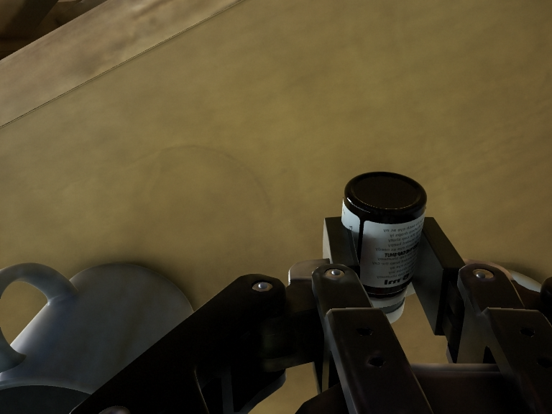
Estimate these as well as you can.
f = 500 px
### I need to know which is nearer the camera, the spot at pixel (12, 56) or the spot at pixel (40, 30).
The spot at pixel (12, 56).

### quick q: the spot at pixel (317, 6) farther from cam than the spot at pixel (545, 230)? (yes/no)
No.

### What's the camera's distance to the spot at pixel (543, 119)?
8.8 inches.

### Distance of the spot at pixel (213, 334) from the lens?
4.0 inches.

